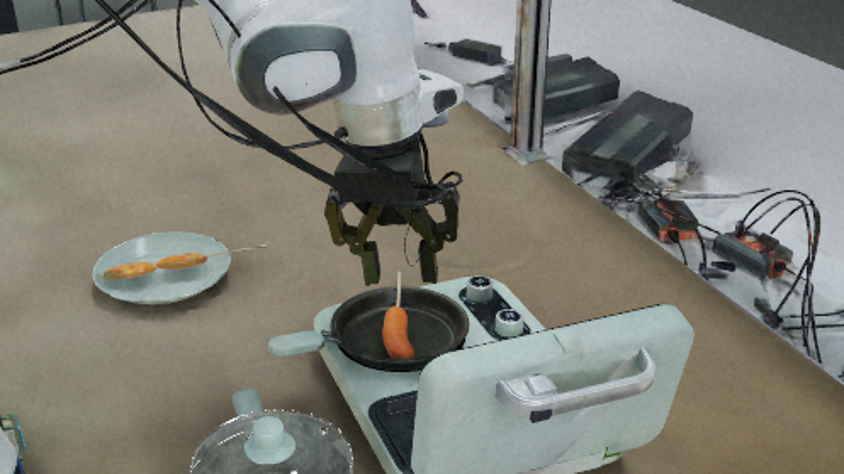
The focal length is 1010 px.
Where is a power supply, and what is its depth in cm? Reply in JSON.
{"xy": [646, 140], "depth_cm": 170.0}
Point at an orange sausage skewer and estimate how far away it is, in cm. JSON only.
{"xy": [398, 338], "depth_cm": 117.9}
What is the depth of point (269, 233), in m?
1.57
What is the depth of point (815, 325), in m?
1.27
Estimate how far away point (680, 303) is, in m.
1.34
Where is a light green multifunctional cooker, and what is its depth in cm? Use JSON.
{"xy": [517, 383], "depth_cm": 86.5}
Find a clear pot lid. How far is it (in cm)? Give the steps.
Position in the image: (294, 461)
Edge pixels: (190, 464), (352, 464)
Size in the image = 352 - 190 = 162 px
Real size ≈ 15.8 cm
Depth = focal length × real size / size in the image = 1010 × 15.8 / 162 = 98.5 cm
